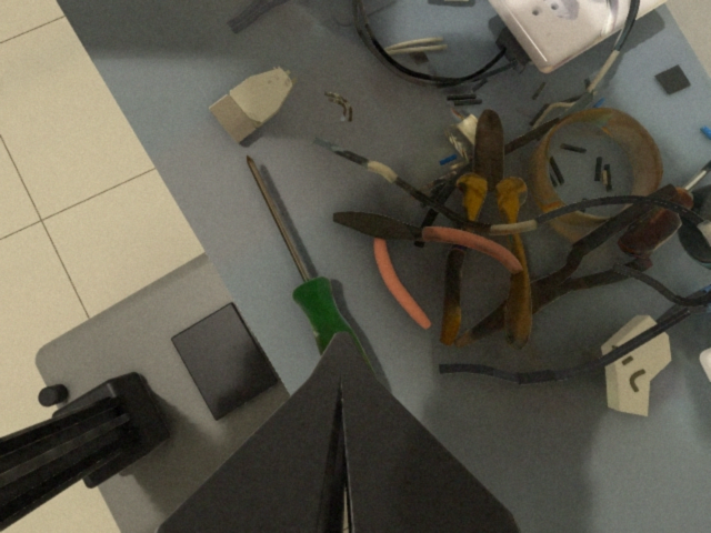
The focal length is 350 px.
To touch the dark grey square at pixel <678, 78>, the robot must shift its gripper 255 mm to the right, 76 mm up and 203 mm forward.
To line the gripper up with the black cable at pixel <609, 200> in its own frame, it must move 14 mm up.
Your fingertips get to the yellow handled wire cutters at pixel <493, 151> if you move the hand 104 mm to the right, 33 mm up and 155 mm forward.
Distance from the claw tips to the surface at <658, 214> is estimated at 241 mm.
